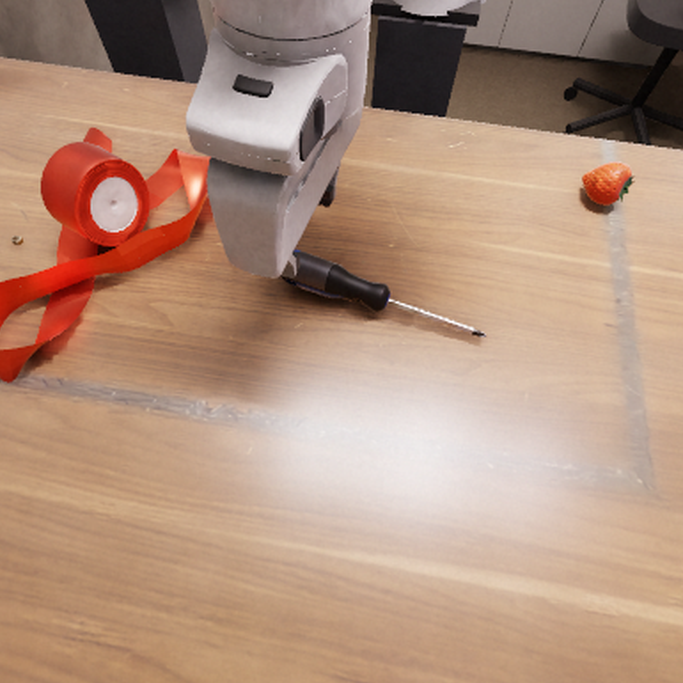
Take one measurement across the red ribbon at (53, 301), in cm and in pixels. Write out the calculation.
Physical size ≈ 23.8 cm
Edge pixels: (3, 381), (136, 170)
Size in the image = √((136 − 3)² + (381 − 170)²) = 249 px
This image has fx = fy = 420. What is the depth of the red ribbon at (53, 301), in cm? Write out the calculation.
Depth = focal length × physical size ÷ size in the image = 420 × 23.8 ÷ 249 = 40.1 cm
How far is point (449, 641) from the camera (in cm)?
30.0
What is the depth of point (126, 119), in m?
0.54
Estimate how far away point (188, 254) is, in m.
0.45
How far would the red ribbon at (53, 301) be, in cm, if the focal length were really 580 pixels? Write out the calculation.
Depth = focal length × physical size ÷ size in the image = 580 × 23.8 ÷ 249 = 55.4 cm
